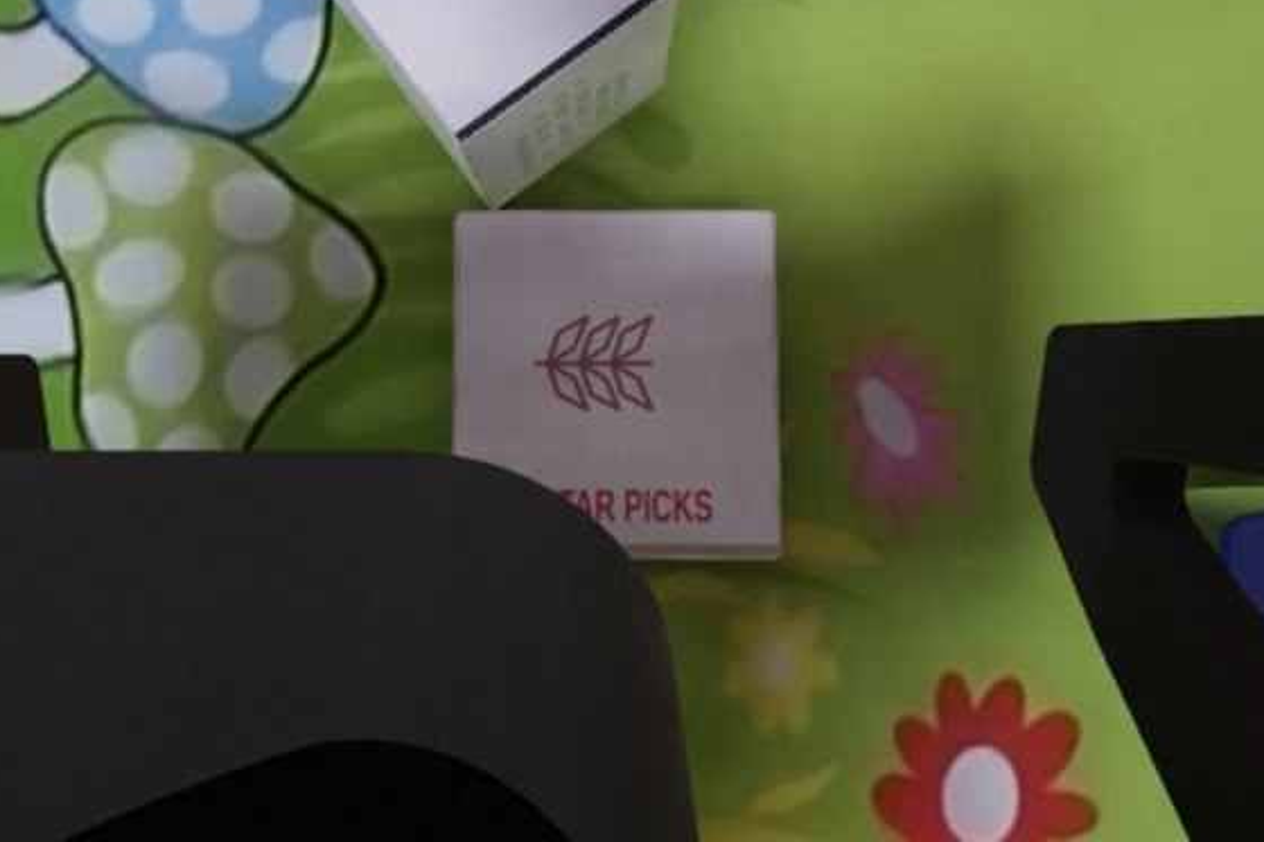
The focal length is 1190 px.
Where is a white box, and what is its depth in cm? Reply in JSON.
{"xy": [669, 389], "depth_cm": 14.2}
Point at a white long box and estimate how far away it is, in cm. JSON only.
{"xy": [583, 32], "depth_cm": 14.2}
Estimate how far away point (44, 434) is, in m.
0.105
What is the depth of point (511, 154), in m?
0.161
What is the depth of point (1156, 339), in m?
0.084
